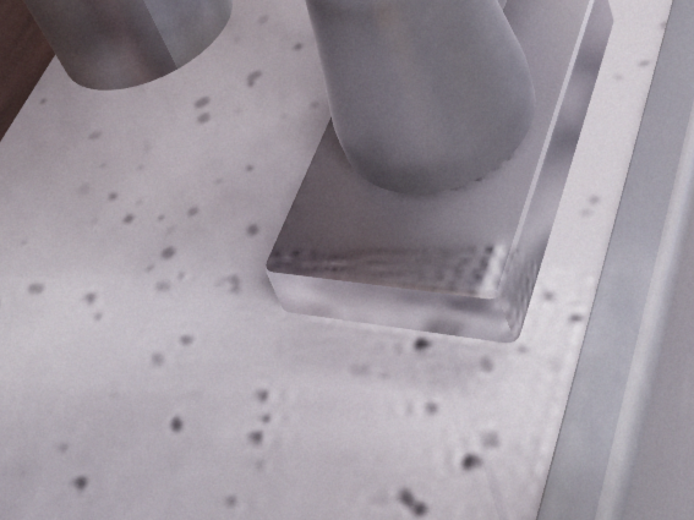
For the log: distance between the spot at (219, 512) and the spot at (233, 346) in inches? Tell me briefly.
Answer:
Roughly 1.5 inches.
From this vantage point, how far off is the spot at (44, 275) in inches? Answer in a sentence.
Answer:
It's 10.5 inches away.
Which is further into the scene, the spot at (219, 512) or the spot at (82, 245)? Answer in a sentence.
Answer:
It's the spot at (82, 245).
Estimate the distance that separates the spot at (82, 245) and the spot at (44, 275). Answer in inches. Tell me briefly.
Answer:
0.5 inches or so.
please estimate depth for the spot at (638, 23)
Answer in inches. Answer in a sentence.
Answer:
I'd estimate 10.0 inches.
need distance the spot at (218, 294) to the spot at (638, 23)
Answer in inches. Tell me briefly.
Answer:
Roughly 4.6 inches in a straight line.
Please tell me the depth of the spot at (218, 294) as seen from the camera. Answer in inches. Tell me briefly.
Answer:
9.6 inches or so.
